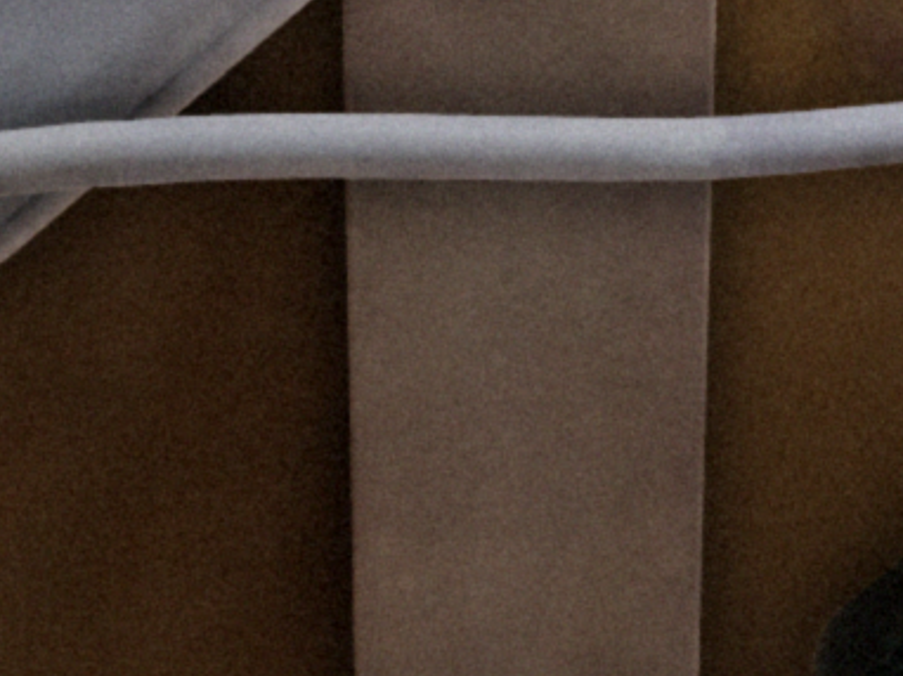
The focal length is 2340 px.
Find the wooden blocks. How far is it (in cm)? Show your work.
Pixel: (507, 670)
Edge pixels: (352, 592), (699, 592)
Size in the image = 699 - 352 = 347 px
Actual size ~ 2.4 cm
Distance = focal length * actual size / size in the image = 2340 * 2.4 / 347 = 16.2 cm
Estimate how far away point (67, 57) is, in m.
0.139
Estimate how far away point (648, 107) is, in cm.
15.3
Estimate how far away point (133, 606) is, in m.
0.179
